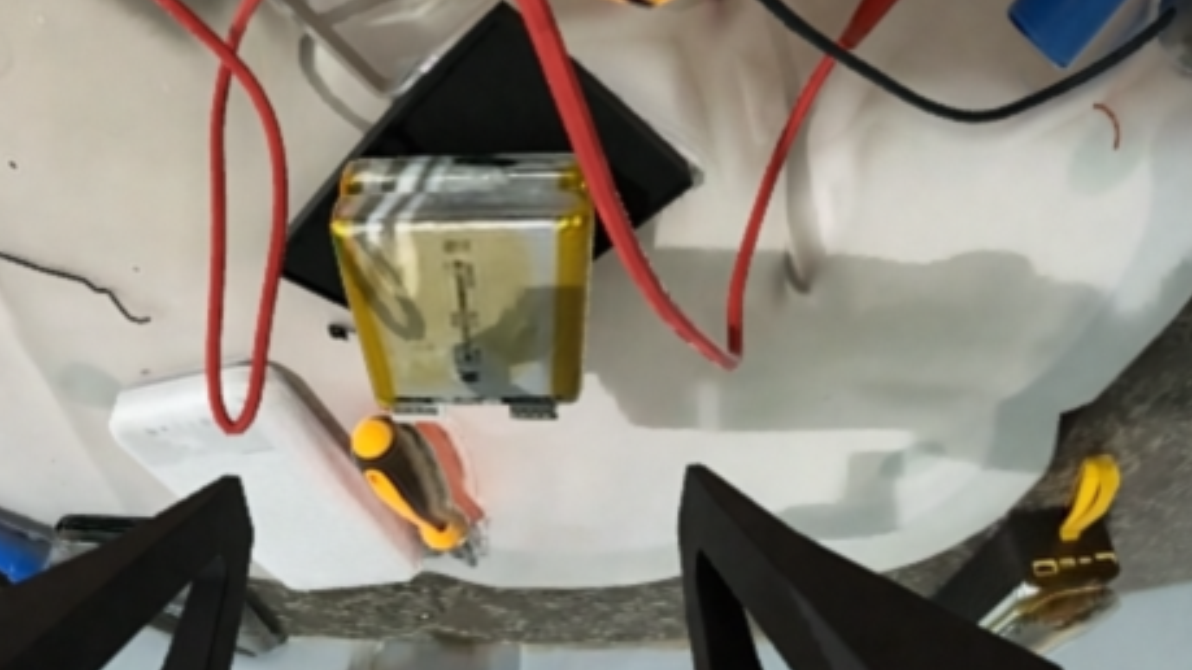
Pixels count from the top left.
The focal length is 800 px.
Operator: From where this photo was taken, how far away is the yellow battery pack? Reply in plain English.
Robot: In this image, the depth of the yellow battery pack is roughly 16.2 cm.
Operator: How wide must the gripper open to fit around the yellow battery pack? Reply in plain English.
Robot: Side to side, the width of the yellow battery pack is about 5.2 cm.
